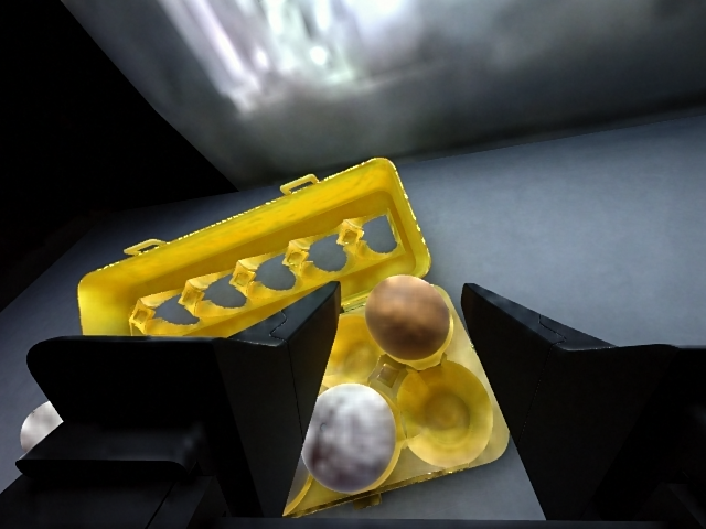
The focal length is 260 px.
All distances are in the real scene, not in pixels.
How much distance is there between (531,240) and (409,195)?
4.73 inches

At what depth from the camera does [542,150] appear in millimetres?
228

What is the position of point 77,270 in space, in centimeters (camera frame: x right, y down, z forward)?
(-39.4, 0.9, 43.2)

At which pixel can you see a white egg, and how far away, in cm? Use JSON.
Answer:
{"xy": [353, 414], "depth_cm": 10.4}

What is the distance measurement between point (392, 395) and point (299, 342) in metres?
0.084

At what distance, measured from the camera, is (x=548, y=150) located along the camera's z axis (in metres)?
0.225

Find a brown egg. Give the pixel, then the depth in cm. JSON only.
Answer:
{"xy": [400, 313], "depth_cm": 11.6}

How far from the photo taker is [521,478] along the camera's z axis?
0.112 meters

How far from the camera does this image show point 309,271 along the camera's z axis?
19.9 cm

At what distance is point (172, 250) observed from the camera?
0.228 meters

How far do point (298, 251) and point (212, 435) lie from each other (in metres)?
0.154

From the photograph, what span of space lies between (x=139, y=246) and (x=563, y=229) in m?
0.311

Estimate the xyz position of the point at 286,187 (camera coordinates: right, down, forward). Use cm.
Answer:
(-4.4, -5.4, 19.1)

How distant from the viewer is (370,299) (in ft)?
0.421

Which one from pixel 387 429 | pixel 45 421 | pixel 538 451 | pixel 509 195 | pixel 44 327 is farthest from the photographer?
pixel 44 327

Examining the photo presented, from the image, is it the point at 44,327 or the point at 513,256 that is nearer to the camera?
the point at 513,256

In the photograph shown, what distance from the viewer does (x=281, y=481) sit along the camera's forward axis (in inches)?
2.58

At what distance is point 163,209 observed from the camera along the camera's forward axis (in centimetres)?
46.1

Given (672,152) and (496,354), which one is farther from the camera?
(672,152)
